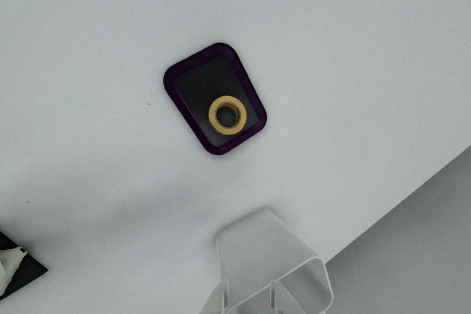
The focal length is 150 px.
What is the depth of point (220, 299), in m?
0.073
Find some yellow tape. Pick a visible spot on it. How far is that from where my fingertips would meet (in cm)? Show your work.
Where the fingertips would meet: pixel (253, 281), depth ≈ 8.8 cm
Yellow tape: pixel (241, 121), depth ≈ 17.5 cm
Ahead = object depth − fingertip depth = 17.5 − 8.8 = 8.7 cm
Right of the fingertips ≈ -0.7 cm
Down from the fingertips ≈ -11.4 cm
Straight-line distance = √(ahead² + right² + down²) = √(8.7² + (-0.7)² + (-11.4)²) = 14.4 cm
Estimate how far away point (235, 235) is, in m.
0.189
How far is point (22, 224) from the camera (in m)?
0.154
